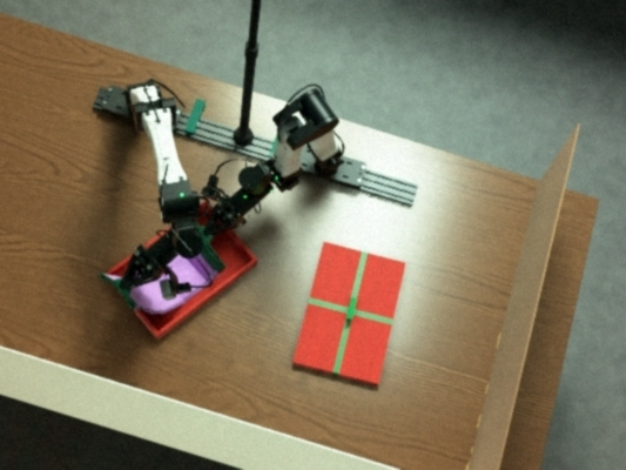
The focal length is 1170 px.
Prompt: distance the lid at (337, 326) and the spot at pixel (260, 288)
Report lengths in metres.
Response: Roughly 0.22 m

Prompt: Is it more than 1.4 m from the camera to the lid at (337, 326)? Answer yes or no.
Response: Yes

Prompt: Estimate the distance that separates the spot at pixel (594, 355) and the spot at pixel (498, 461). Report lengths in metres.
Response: Roughly 1.36 m

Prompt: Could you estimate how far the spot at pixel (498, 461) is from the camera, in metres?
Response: Roughly 2.48 m

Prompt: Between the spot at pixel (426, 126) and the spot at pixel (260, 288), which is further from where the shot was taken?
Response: The spot at pixel (426, 126)

